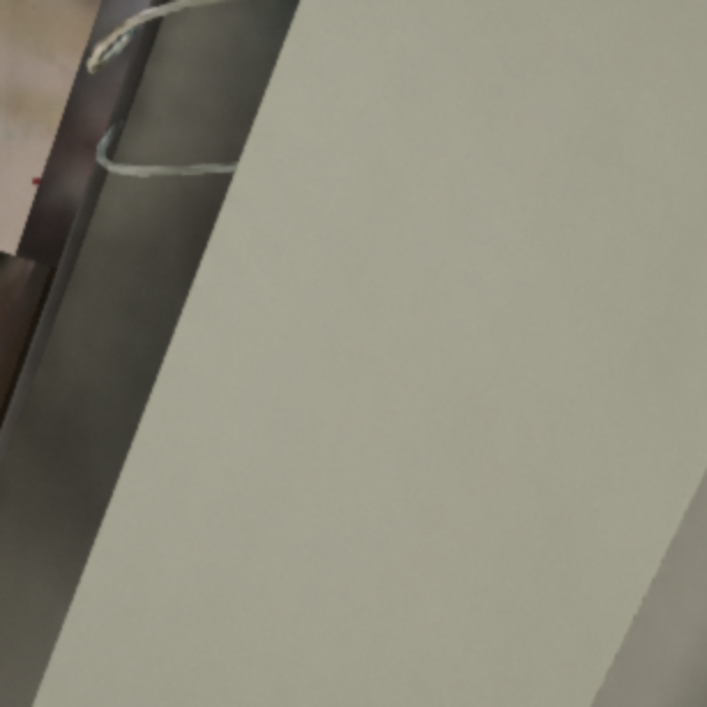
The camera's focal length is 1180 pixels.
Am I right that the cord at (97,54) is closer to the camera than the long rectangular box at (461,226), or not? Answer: no
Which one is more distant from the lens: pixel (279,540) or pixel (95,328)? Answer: pixel (95,328)
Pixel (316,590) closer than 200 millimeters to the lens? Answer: no
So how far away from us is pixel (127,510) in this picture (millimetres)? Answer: 379 millimeters
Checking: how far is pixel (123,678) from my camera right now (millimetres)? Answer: 390 millimeters
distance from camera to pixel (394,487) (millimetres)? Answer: 352 millimeters
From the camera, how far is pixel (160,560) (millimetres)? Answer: 379 millimeters
